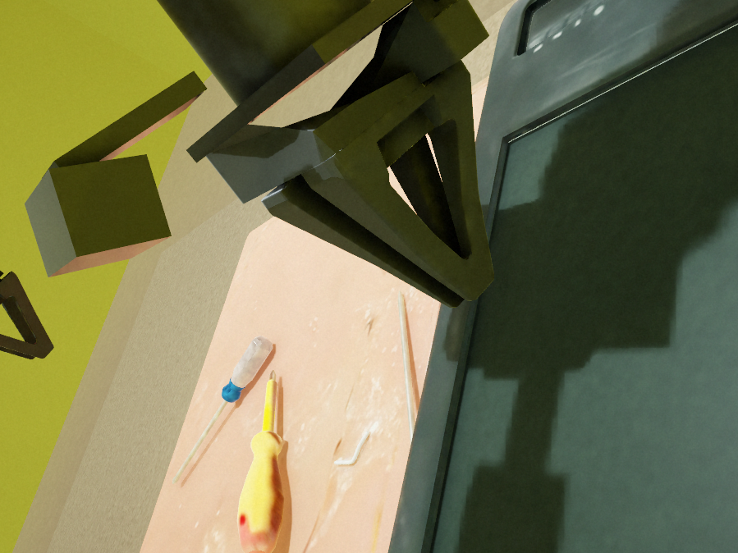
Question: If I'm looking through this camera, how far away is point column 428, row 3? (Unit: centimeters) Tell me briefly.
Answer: Its depth is about 22.7 centimeters.

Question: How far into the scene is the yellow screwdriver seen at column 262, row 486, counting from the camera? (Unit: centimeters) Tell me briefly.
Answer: I'd say 46.8 centimeters.

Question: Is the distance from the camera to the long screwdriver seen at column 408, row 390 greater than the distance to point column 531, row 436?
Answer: yes

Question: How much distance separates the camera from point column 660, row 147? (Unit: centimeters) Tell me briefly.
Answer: 26.3 centimeters.

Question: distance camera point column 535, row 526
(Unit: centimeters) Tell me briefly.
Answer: Its depth is about 23.6 centimeters.

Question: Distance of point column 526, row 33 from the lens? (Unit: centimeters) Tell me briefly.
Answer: Estimated at 37.5 centimeters.

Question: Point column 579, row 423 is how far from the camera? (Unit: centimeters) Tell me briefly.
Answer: About 23.9 centimeters from the camera.

